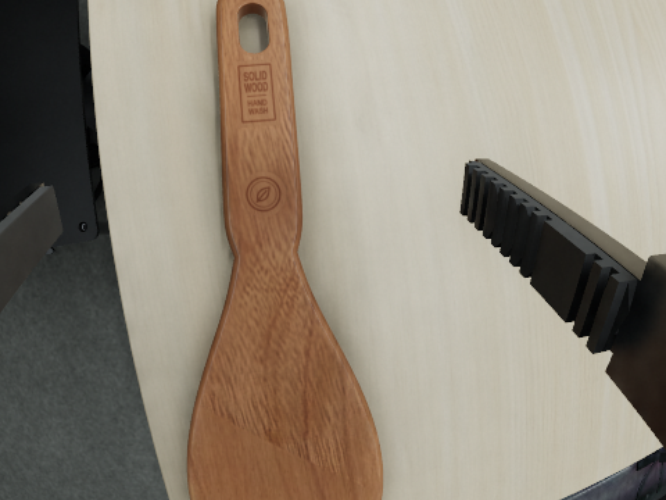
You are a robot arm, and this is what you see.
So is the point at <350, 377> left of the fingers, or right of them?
Right.
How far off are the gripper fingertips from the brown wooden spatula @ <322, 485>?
Around 11.7 cm.
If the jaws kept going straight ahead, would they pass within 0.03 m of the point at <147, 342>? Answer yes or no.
No.
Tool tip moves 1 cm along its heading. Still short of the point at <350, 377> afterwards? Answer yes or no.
Yes.
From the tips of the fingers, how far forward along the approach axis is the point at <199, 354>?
Around 3.3 cm.
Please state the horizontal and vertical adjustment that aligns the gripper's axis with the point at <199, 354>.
2.2 cm to the left; 7.1 cm down.
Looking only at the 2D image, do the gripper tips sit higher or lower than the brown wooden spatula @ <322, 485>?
Higher.
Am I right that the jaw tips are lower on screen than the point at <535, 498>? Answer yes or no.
No.
